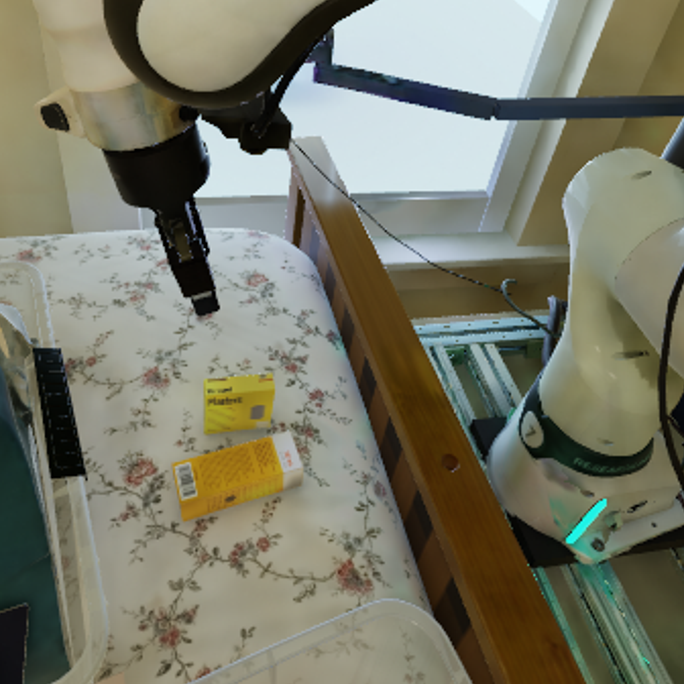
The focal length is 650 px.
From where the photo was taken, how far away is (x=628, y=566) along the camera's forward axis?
813 millimetres

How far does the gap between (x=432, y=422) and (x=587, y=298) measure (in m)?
0.217

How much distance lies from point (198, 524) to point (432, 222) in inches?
39.47

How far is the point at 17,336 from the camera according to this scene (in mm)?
627

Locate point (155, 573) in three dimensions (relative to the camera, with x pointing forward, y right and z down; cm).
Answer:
(70.9, -19.8, 22.9)

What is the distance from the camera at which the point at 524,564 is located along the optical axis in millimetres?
649

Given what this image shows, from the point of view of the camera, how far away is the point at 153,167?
17.49 inches

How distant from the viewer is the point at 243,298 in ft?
3.129

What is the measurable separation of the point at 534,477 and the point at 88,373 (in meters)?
0.546

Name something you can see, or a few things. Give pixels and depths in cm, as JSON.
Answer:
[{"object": "orange small box", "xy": [275, 452], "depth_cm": 75.9}]

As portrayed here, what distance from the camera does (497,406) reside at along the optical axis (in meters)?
0.890

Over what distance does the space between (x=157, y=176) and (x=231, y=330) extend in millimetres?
468

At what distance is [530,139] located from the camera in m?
1.407

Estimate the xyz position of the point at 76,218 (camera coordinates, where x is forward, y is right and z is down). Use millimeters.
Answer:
(1252, -546, -255)

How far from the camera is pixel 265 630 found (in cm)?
68.4
